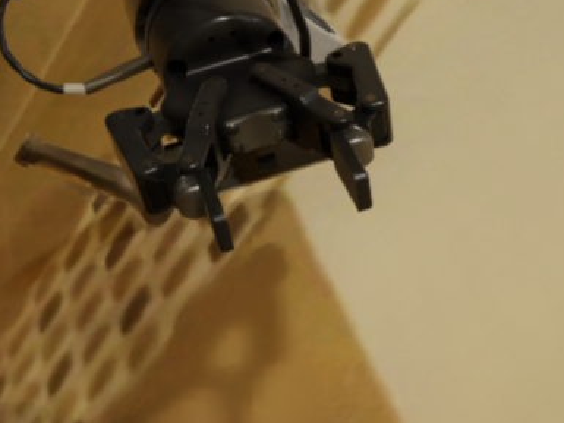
Can you tell me whether the metal bathroom fixture seen at (37, 151) or the point at (213, 204) is closer to the camera?
Answer:
Looks like the point at (213, 204).
What's the depth to the point at (164, 157)? I need it in cm.
Answer:
It's 57.4 centimetres away.
Depth of the point at (369, 148) from the viewer? I need it in cm.
Answer:
The camera is 44.3 centimetres from the point at (369, 148).
For this image, determine the depth of the point at (249, 130). I need it in cm.
Answer:
I'd say 46.8 centimetres.
depth from camera for the point at (301, 75)
I need it in cm.
Answer:
Approximately 48.2 centimetres.
I want the one farther from the camera, the point at (123, 177) or the point at (227, 135).
Answer:
Farther: the point at (123, 177)
